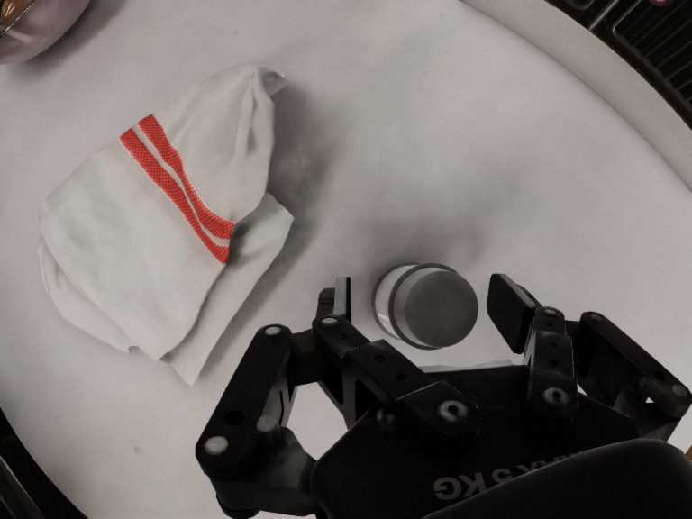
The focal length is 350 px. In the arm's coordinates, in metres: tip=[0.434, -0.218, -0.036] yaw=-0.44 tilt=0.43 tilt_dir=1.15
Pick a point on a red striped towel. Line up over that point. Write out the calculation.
Red striped towel: at (195, 222)
Spot straight below the gripper: (408, 289)
Error right in the picture: about -0.109 m
Error up in the picture: about 0.035 m
Picture right, in the arm's axes = (cos(yaw), sin(yaw)) = (cos(-0.44), sin(-0.44)) = (0.905, -0.426)
Picture up, in the arm's axes = (-sin(yaw), cos(yaw)) = (0.426, 0.905)
Move = error right * picture right + error up * picture up = -0.109 * (0.905, -0.426) + 0.035 * (0.426, 0.905) = (-0.084, 0.078) m
New position = tip + move = (0.434, -0.218) + (-0.084, 0.078) = (0.350, -0.140) m
Length of the move = sqrt((-0.084)^2 + 0.078^2) = 0.115 m
Lined up before the move (within 0.02 m)? 0.115 >= 0.02, so no
